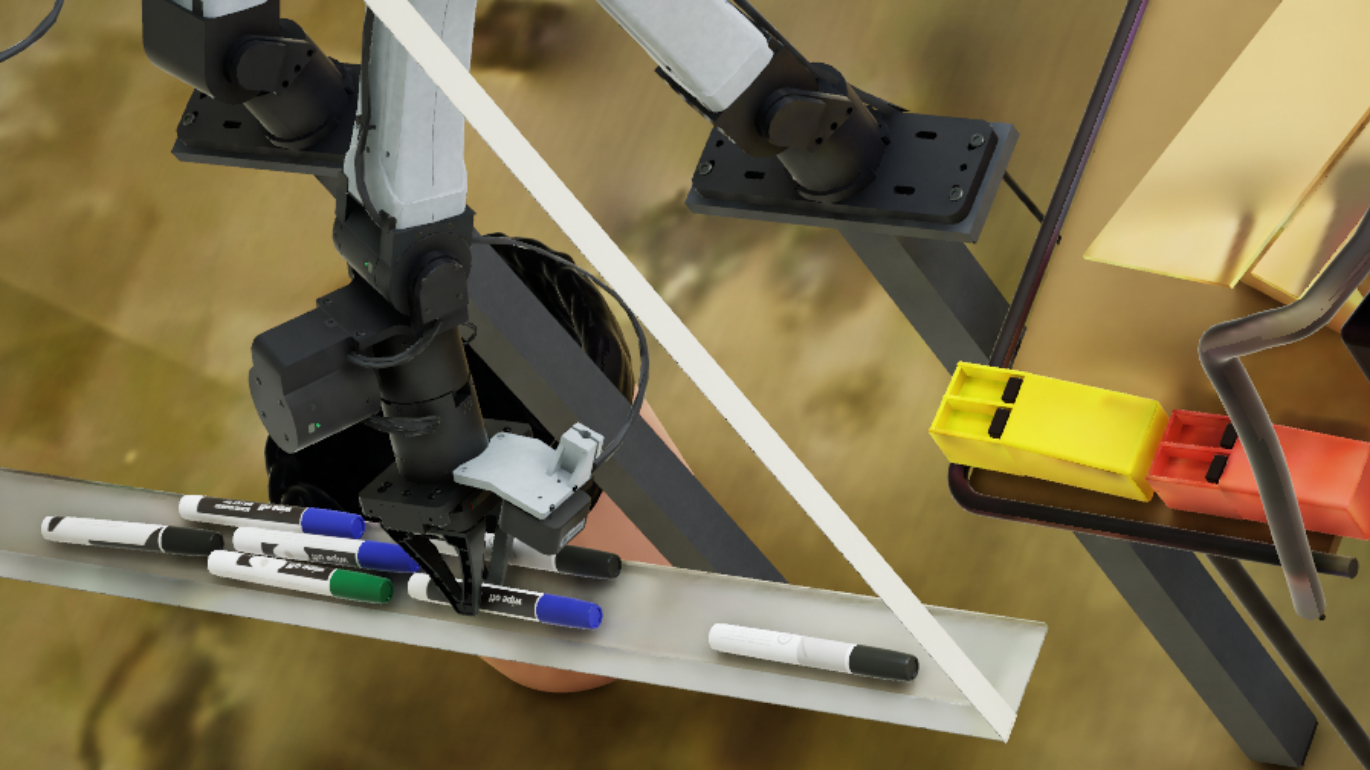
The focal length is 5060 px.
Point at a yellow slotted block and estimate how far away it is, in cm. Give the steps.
Pixel: (987, 402)
Edge pixels: (1038, 477), (1058, 379)
Apparent span = sqrt((1058 - 1038)**2 + (477 - 379)**2) = 100 px
Actual span ~ 6.2 cm
Depth = focal length * actual span / apparent span = 5060 * 6.2 / 100 = 313.7 cm
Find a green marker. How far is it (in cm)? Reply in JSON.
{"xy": [226, 566], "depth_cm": 321.0}
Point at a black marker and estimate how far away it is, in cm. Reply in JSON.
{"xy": [109, 532], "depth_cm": 326.7}
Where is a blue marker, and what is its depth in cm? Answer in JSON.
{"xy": [294, 515], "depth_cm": 320.4}
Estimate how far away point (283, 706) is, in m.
4.230
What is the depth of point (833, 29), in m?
4.330
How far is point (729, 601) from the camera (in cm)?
304.4
